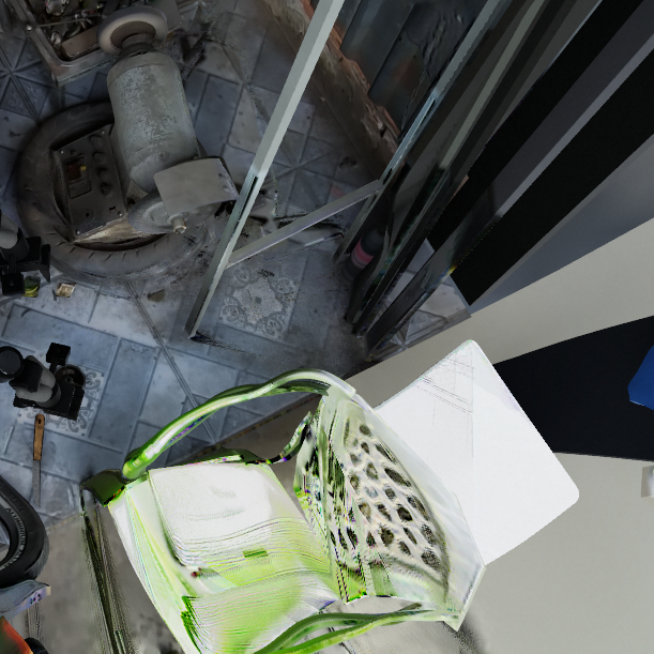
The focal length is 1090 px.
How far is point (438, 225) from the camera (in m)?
2.550
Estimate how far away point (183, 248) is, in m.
2.455
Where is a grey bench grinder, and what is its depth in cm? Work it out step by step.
Position in the image: (132, 153)
Opposite edges: (118, 9), (158, 233)
Apparent span = √((158 − 118)² + (233 − 9)²) = 228 px
Physical span ≈ 45.4 cm
Depth = focal length × physical span / apparent span = 1090 × 45.4 / 228 = 217.0 cm
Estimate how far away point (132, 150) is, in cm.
213.4
